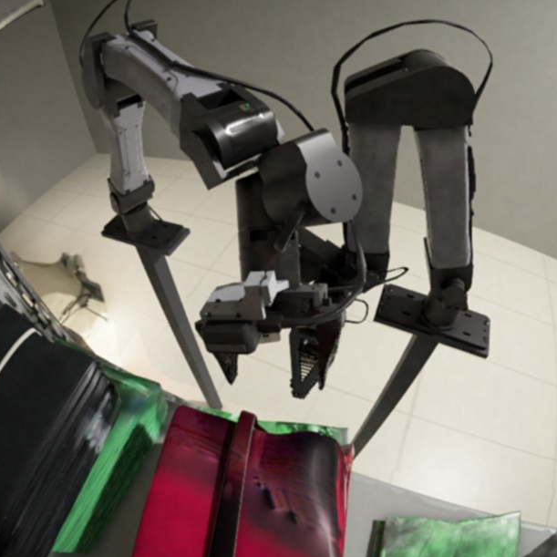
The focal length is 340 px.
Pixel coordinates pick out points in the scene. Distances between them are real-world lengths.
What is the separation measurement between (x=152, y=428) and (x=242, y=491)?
19.5 centimetres

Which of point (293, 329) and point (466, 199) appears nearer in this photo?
point (466, 199)

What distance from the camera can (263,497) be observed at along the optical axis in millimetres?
262

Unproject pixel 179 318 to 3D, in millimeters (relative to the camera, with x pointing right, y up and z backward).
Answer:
(-279, -111, -934)

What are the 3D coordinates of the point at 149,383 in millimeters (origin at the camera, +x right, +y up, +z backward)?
(-152, -123, -372)

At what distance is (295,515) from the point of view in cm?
24.9

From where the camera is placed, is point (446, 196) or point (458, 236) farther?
point (458, 236)

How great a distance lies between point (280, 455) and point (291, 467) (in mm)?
17

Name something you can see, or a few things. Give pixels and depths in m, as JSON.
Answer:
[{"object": "flat green rectangle", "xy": [376, 553], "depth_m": 0.301}]

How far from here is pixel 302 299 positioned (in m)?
0.295

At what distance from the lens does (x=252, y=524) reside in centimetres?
24.2

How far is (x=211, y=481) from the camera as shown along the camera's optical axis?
266 millimetres

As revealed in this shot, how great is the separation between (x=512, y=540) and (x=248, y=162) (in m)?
0.534

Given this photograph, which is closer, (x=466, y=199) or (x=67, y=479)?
(x=67, y=479)

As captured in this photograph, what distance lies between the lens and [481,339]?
49.6 cm

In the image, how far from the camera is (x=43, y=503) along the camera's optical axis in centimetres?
21.3

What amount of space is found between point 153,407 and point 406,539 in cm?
35.0

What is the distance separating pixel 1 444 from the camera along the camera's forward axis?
207mm
